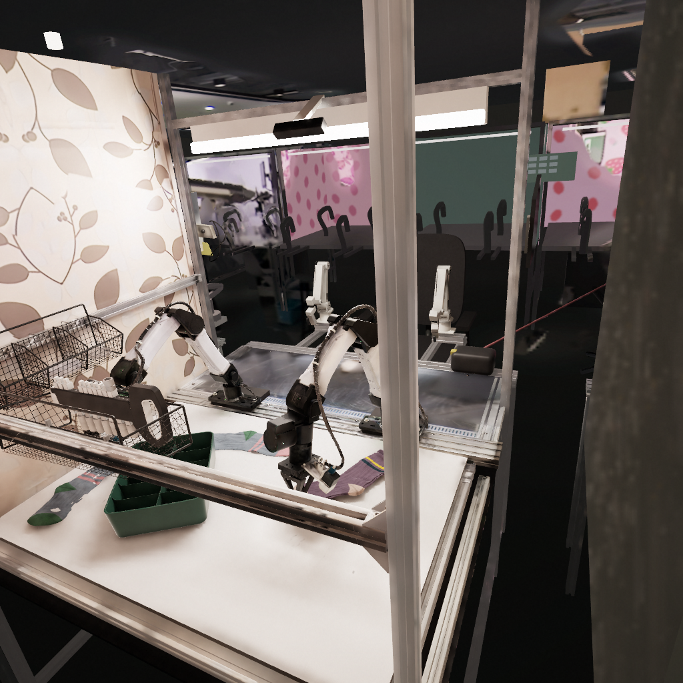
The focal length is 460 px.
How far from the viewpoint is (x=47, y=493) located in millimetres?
1300

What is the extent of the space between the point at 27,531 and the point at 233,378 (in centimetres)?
70.4

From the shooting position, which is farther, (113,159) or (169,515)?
(113,159)

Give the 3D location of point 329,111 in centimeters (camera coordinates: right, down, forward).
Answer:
(-3.8, -70.5, 139.8)

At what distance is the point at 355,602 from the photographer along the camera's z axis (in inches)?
35.67

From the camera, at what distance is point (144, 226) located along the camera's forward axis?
163.8cm

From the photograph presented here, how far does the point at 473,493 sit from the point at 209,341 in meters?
0.942

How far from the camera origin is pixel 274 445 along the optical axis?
1060mm

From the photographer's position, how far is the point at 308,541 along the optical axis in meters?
1.061

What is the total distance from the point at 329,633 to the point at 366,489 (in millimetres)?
400

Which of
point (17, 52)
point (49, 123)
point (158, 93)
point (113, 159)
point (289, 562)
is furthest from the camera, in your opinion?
point (158, 93)

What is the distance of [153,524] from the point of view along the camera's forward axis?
1.112 meters

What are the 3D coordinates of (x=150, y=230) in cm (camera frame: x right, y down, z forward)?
(-69.6, -40.4, 166.4)

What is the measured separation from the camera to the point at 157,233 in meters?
1.696

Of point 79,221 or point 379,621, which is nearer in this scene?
point 379,621

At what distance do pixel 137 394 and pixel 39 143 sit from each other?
92.0 cm

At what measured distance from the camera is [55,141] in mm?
1330
